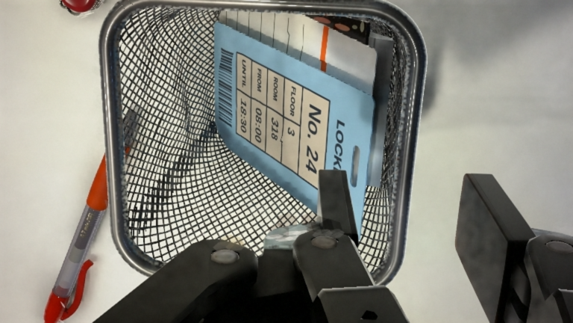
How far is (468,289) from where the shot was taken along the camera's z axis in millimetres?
339

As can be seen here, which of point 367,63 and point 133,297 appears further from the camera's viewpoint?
point 367,63

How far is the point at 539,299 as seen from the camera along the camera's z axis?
0.373 feet

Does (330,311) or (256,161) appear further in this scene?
(256,161)

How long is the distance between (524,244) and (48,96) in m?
0.264

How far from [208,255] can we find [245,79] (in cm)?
16.8

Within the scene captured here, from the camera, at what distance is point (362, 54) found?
22.4 centimetres

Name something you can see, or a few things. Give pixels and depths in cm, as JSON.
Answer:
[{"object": "mesh basket", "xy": [393, 250], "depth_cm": 21.2}, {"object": "pen", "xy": [86, 223], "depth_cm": 34.2}, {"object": "blue card", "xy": [252, 108], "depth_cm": 28.1}]

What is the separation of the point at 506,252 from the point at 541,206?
0.200 m

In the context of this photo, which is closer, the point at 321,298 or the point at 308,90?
the point at 321,298

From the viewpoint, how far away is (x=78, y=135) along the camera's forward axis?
338 mm

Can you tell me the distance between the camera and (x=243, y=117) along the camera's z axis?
0.946ft

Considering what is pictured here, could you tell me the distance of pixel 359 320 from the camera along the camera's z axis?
9.5 centimetres

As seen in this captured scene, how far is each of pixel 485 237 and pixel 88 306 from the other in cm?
28.0

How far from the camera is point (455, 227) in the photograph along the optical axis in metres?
0.328

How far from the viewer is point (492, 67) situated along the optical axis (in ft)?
0.981

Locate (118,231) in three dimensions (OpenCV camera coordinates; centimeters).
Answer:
(-5.7, 2.3, 22.5)

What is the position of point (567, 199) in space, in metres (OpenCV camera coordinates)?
(0.132, 0.018, 0.316)
